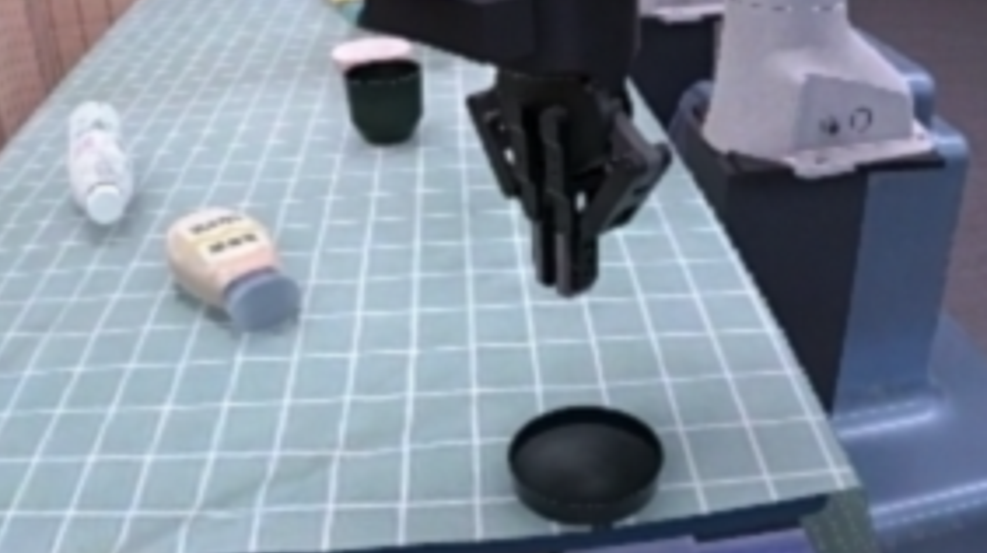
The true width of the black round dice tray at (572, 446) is 3.3 inches.
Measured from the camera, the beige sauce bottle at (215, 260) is 26.5 inches away.
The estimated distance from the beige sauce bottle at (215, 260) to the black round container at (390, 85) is 11.2 inches.
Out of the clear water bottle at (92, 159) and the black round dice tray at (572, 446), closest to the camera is the black round dice tray.
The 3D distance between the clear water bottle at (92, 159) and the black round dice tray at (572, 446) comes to 20.2 inches.
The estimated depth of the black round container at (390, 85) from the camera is 34.8 inches.
